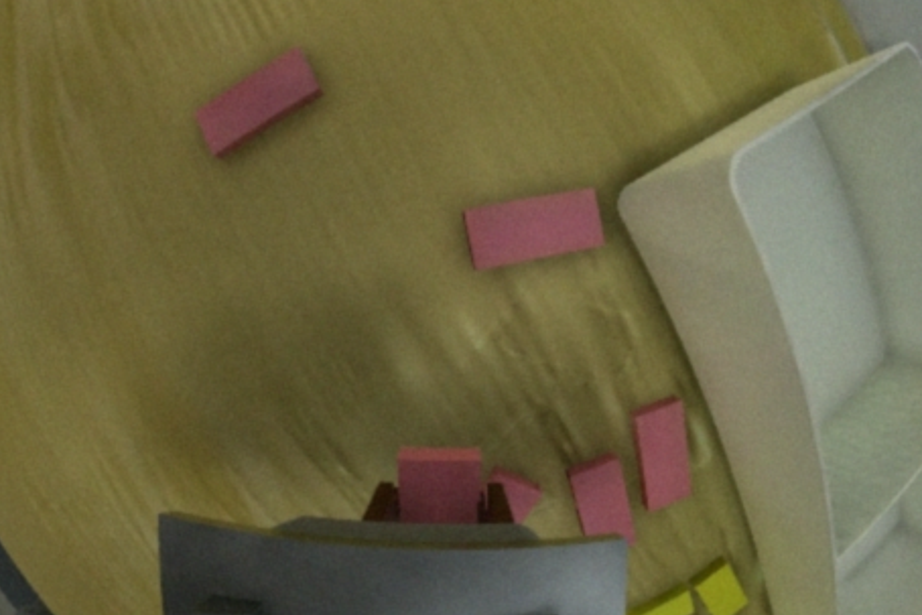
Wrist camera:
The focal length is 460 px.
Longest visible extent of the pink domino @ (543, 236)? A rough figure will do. About 5 cm, I think.
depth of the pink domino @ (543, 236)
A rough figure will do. About 15 cm from the camera.
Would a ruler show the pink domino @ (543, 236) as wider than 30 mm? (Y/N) N
